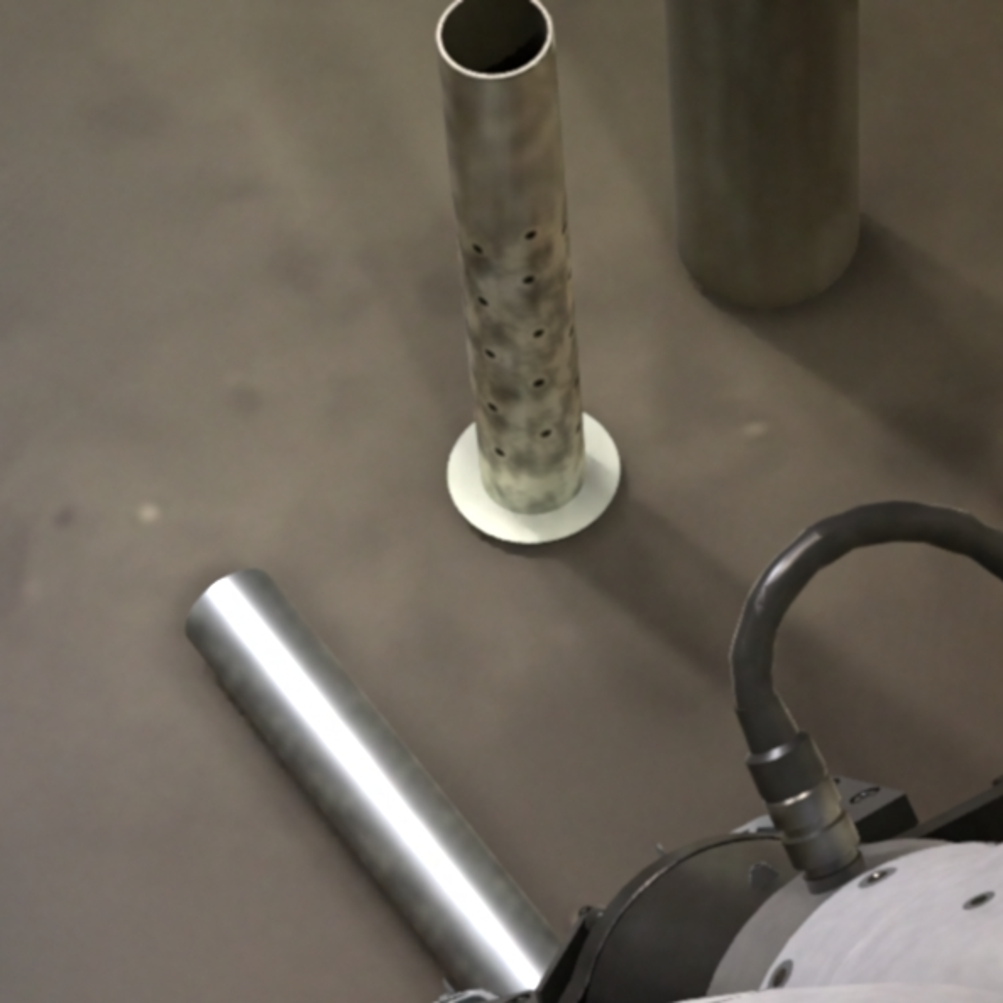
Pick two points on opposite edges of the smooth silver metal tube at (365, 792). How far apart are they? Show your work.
Physical size ≈ 2.2 cm
Opposite edges: (331, 820), (414, 754)
Size in the image = √((414 − 331)² + (820 − 754)²) = 106 px
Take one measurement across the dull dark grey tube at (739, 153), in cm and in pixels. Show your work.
Physical size ≈ 4.0 cm
Opposite edges: (671, 153), (858, 153)
Size in the image = 858 − 671 = 187 px
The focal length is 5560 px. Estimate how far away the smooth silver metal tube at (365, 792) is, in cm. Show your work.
Depth = focal length × physical size ÷ size in the image = 5560 × 2.2 ÷ 106 = 115.4 cm
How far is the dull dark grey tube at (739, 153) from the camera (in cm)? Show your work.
Depth = focal length × physical size ÷ size in the image = 5560 × 4.0 ÷ 187 = 118.9 cm
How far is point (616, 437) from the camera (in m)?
1.21
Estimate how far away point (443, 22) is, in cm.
108.0
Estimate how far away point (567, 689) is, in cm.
117.7
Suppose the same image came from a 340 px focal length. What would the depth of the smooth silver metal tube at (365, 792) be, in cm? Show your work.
Depth = focal length × physical size ÷ size in the image = 340 × 2.2 ÷ 106 = 7.1 cm
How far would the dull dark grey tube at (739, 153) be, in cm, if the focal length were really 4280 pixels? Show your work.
Depth = focal length × physical size ÷ size in the image = 4280 × 4.0 ÷ 187 = 91.6 cm
